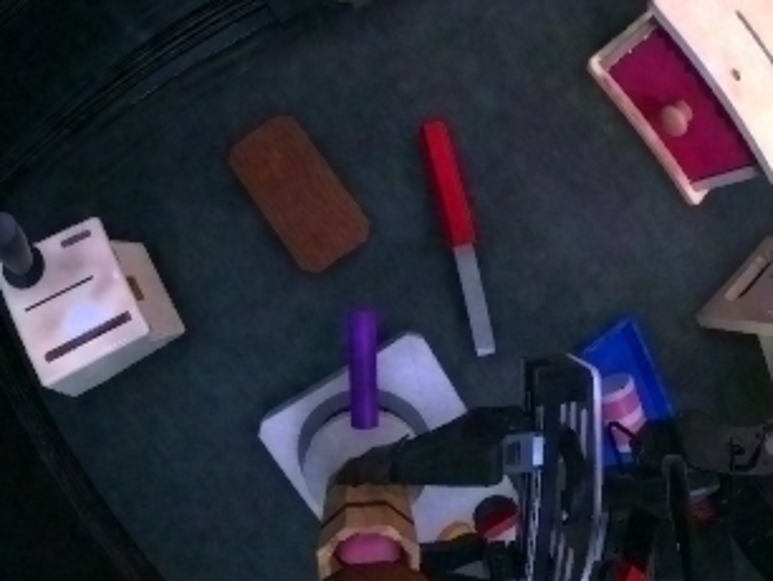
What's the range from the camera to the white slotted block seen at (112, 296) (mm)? 213 mm.
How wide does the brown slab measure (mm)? 55 mm.
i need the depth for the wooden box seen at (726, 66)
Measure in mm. 209 mm.
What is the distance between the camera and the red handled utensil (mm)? 312 mm.
